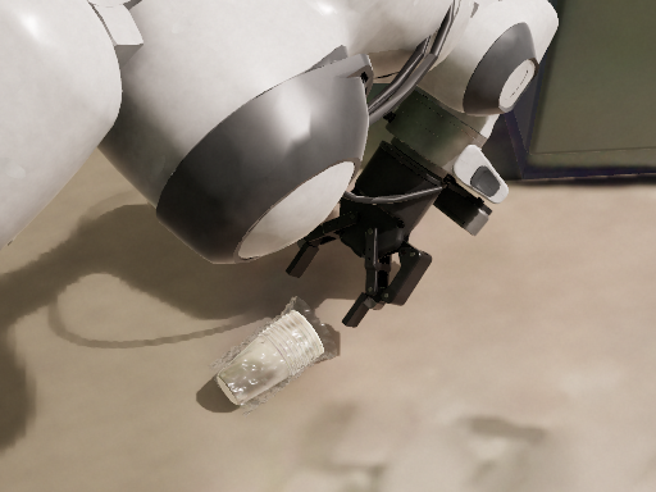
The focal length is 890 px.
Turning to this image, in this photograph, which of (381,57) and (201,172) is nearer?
(201,172)

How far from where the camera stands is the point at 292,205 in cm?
38.4

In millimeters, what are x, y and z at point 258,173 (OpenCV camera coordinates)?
(-29, -30, 367)

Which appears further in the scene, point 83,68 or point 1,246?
point 1,246

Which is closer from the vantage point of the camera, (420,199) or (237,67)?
(237,67)

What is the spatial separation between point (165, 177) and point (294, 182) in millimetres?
56

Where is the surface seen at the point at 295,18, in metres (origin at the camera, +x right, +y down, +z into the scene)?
(-0.015, -0.103, 0.404)

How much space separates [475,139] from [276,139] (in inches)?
19.36

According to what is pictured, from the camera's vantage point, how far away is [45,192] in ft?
1.129

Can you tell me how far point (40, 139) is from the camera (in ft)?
1.059

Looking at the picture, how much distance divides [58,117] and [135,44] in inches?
2.34

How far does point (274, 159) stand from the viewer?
36.7 cm

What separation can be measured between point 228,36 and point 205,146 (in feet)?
0.162

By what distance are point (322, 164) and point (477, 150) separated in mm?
477

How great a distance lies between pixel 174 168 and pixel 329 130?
6.8 centimetres

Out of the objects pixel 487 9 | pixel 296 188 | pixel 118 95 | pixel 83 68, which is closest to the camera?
pixel 83 68

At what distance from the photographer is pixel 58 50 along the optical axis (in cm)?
31.6

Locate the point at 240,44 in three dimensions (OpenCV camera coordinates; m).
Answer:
(-0.037, -0.085, 0.378)

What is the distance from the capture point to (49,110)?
31.9cm

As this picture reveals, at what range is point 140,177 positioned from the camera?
1.300 ft

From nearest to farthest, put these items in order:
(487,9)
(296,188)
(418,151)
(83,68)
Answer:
(83,68)
(296,188)
(487,9)
(418,151)

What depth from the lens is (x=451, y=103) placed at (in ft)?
2.462

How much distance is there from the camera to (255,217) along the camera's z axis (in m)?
0.377
